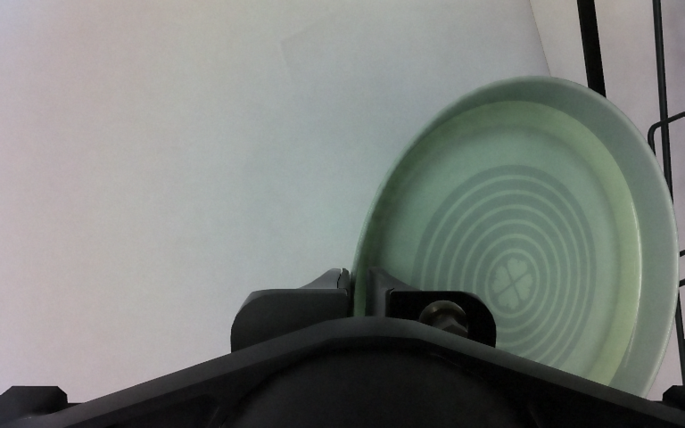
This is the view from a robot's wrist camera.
Depth-wise, which is further back, the point at <98, 415> or the point at <149, 226>?
Answer:
The point at <149, 226>, by depth.
Depth-wise, which is further back, the point at <149, 221> or the point at <297, 354>?
Answer:
The point at <149, 221>, by depth.
Depth-wise, which is further back, the black dish rack @ <665, 150> or the point at <561, 207>?
Answer:
The black dish rack @ <665, 150>, by depth.
The black dish rack @ <665, 150> is how far from the point at <149, 226>? Use metres.
Answer:
About 0.321 metres, straight-line.
